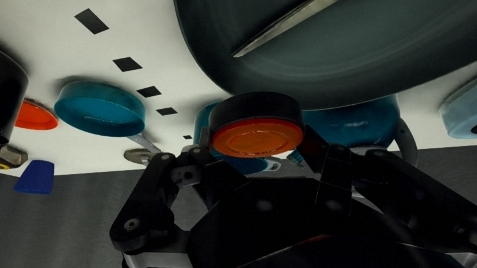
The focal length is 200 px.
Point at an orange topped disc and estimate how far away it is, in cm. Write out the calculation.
Location: (267, 113)
Opposite edges: (209, 130), (303, 118)
Size in the image = √((303 - 209)² + (130 - 118)²) = 95 px
True size ≈ 6.4 cm
Depth = focal length × true size / size in the image = 200 × 6.4 / 95 = 13.5 cm
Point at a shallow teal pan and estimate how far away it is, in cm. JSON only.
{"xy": [71, 106], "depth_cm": 29.3}
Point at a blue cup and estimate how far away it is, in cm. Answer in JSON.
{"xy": [30, 179], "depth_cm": 50.3}
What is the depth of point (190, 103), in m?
0.289
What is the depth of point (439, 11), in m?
0.161
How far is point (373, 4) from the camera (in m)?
0.154
